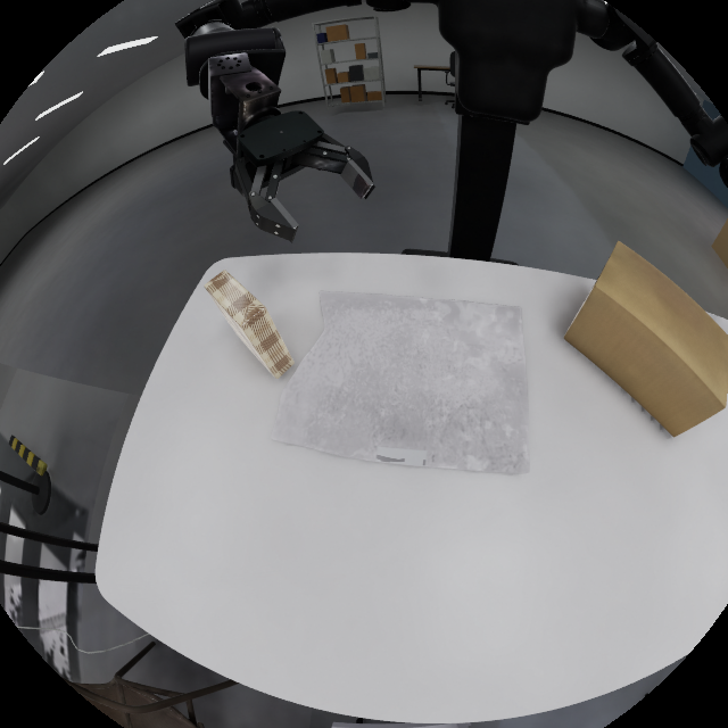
Say which is nearer to the lens: the beige plaid box at (257, 334) or the spot at (523, 104). For the beige plaid box at (257, 334) versus the spot at (523, 104), closer to the camera is the beige plaid box at (257, 334).
what is distance of the spot at (190, 414) to the camera
(in metres) The spot at (190, 414) has a depth from the camera of 0.34 metres.
Distance from the brown cardboard carton at (640, 304) to the spot at (523, 104)? (in metres) A straight line from the spot at (523, 104) to the brown cardboard carton at (640, 304) would be 0.47 metres long.
How far away from the viewer does the bubble wrap at (464, 402) sit? (in metres) Relative to the camera, the bubble wrap at (464, 402) sits at a depth of 0.31 metres.
What is the depth value of the brown cardboard carton at (640, 304)? (in metres) The brown cardboard carton at (640, 304) has a depth from the camera of 0.23 metres.
Can you tell how far the spot at (254, 544) is from the camera? (in metres) In camera coordinates, the spot at (254, 544) has a depth of 0.25 metres.
Which sits in front relative to the camera, the spot at (552, 600) or the spot at (228, 393)? Depth-wise, of the spot at (552, 600) and the spot at (228, 393), the nearer is the spot at (552, 600).
